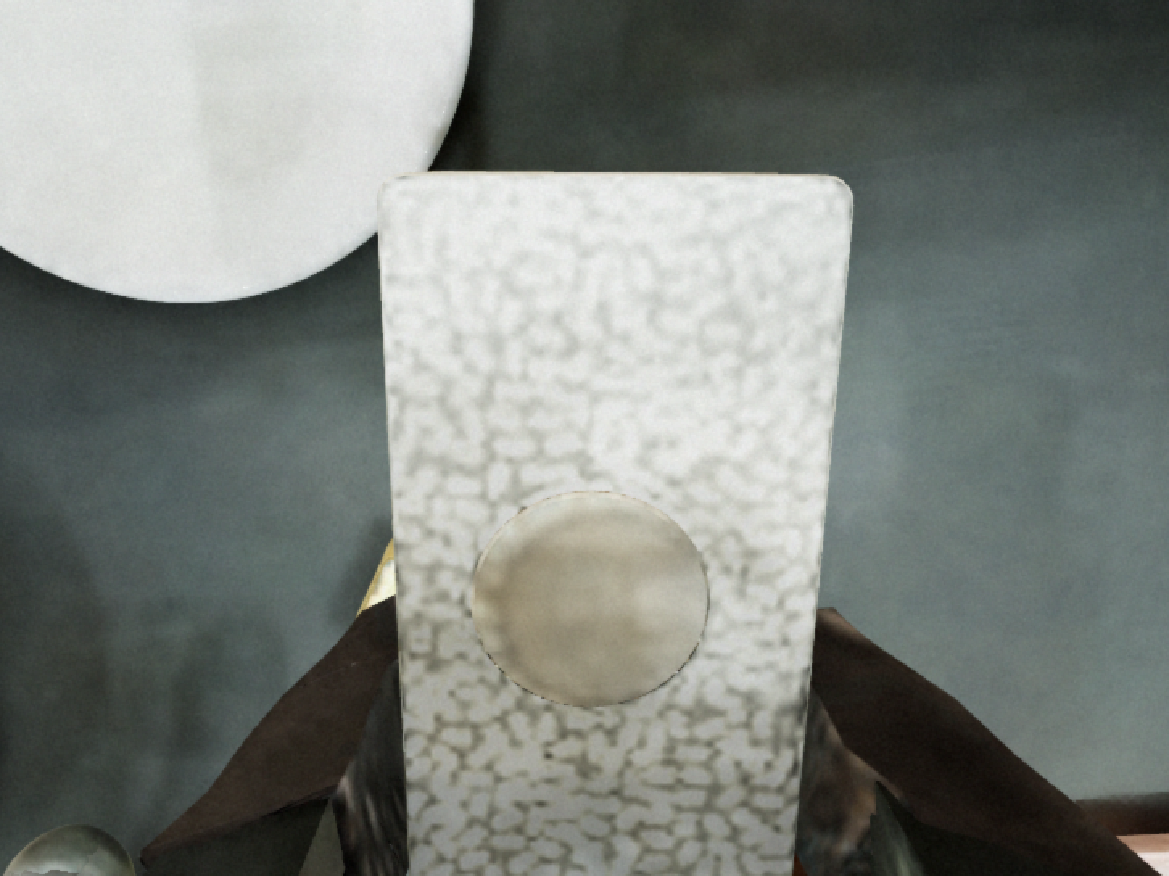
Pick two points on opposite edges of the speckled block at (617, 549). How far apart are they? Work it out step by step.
Actual size ≈ 3.6 cm
Opposite edges: (393, 548), (821, 551)
Size in pixels = √((821 - 393)² + (551 - 548)²) = 428 px
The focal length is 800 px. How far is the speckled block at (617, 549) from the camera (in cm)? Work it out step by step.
Depth = focal length × actual size / size in pixels = 800 × 3.6 / 428 = 6.7 cm
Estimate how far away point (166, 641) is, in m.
0.163
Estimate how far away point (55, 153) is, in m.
0.133
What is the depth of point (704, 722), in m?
0.071
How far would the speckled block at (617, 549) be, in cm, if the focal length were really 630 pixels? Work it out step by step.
Depth = focal length × actual size / size in pixels = 630 × 3.6 / 428 = 5.3 cm
